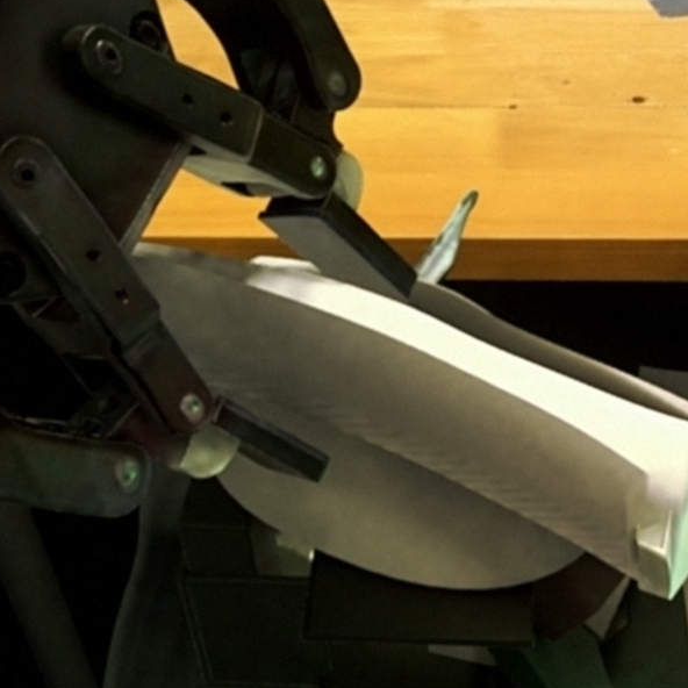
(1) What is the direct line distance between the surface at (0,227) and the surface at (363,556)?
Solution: Best guess: 14 cm.
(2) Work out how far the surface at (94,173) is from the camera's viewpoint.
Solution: Estimated at 21 cm.
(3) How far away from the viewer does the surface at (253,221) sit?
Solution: It's about 60 cm away.
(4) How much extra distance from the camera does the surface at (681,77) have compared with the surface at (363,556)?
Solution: Looks like 40 cm.
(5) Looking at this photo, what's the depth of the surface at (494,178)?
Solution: Approximately 62 cm.
